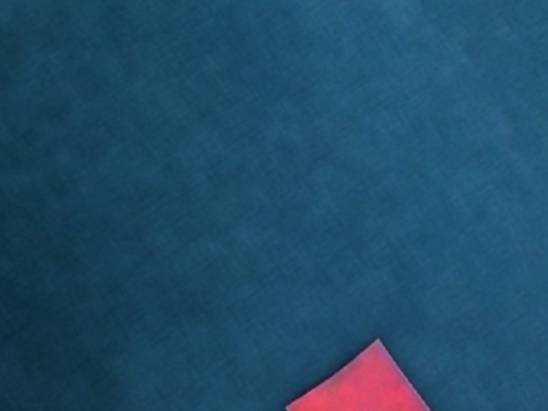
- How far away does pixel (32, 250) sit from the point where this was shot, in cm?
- Around 28.5cm
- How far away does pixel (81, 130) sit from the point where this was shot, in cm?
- Around 29.5cm
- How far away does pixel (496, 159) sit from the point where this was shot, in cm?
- Around 31.8cm
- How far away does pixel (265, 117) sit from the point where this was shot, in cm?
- Around 30.7cm
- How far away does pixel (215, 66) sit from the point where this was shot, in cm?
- Around 30.7cm
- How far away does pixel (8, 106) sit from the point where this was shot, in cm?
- Around 29.3cm
